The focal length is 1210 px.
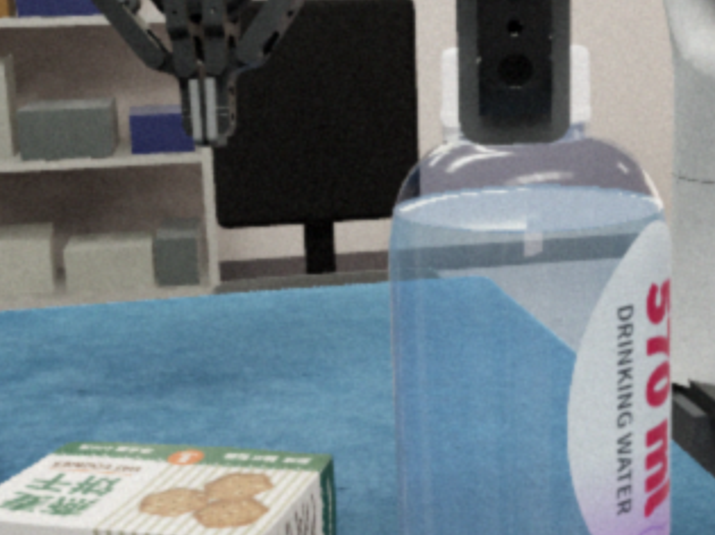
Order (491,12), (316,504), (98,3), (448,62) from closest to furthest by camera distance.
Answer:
(491,12) → (448,62) → (316,504) → (98,3)

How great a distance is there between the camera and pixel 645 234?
0.241 m

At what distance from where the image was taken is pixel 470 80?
0.771 ft

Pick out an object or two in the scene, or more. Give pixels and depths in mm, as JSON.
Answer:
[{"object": "cookie box", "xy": [66, 513], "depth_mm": 566}]

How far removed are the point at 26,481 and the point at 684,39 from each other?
50.2 centimetres

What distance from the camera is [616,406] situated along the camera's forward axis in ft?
0.795

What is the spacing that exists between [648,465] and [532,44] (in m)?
0.092

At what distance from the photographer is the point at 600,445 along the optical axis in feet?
0.795

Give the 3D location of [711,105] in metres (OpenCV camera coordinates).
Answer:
(0.232, -0.107, 0.784)

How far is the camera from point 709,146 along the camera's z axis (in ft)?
2.594

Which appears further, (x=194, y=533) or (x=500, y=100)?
(x=194, y=533)

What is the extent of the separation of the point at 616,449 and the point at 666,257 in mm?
41

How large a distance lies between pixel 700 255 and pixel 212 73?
0.351 metres

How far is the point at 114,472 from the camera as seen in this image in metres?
0.610

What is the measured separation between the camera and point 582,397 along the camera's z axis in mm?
239

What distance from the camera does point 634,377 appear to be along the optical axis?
9.61 inches

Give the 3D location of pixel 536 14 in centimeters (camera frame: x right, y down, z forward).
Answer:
(3.3, -4.7, 22.4)

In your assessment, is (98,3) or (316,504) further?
(98,3)
